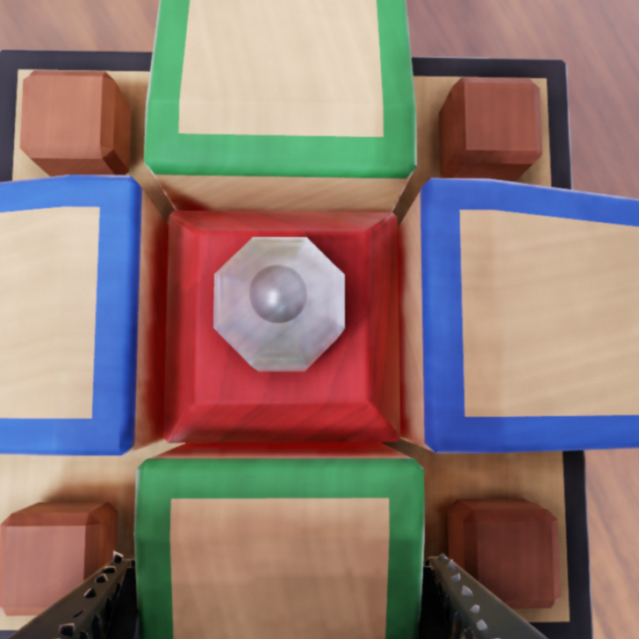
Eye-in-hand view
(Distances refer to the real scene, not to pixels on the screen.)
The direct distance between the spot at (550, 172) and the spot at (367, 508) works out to 68 mm.
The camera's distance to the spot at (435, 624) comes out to 74 mm.
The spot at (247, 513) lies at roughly 72 mm from the camera.
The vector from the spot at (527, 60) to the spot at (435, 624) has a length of 90 mm.
